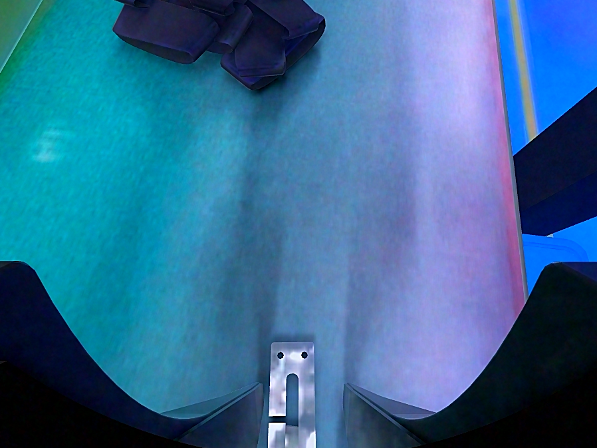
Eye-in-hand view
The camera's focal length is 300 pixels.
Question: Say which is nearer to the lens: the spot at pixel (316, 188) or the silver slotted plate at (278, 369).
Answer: The silver slotted plate at (278, 369).

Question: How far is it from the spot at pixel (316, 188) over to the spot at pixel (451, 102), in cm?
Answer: 10 cm.

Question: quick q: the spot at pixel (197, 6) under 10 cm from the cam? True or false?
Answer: False.

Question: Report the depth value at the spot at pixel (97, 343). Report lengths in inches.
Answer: 5 in.

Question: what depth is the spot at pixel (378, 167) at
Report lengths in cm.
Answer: 16 cm.

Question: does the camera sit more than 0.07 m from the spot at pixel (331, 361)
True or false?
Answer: True.

